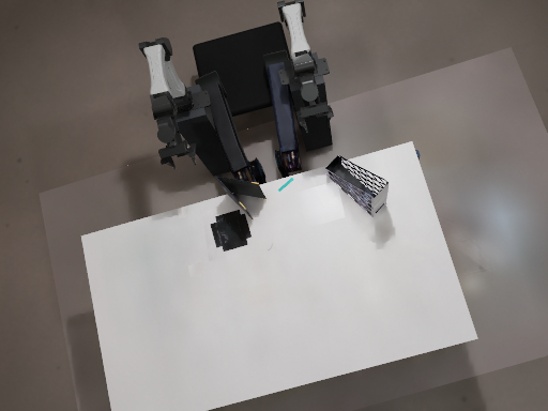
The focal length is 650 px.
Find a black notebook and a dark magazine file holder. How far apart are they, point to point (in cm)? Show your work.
Black notebook: at (246, 187), depth ≈ 239.7 cm
Dark magazine file holder: at (336, 172), depth ≈ 250.0 cm
Gap across the image ≈ 34.8 cm
Depth gap = 250.0 − 239.7 = 10.3 cm
Distance = √(gap across the image² + depth gap²) = √(34.8² + 10.3²) = 36.3 cm
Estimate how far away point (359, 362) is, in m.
2.32
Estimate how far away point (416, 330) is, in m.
2.32
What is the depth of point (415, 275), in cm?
237.0
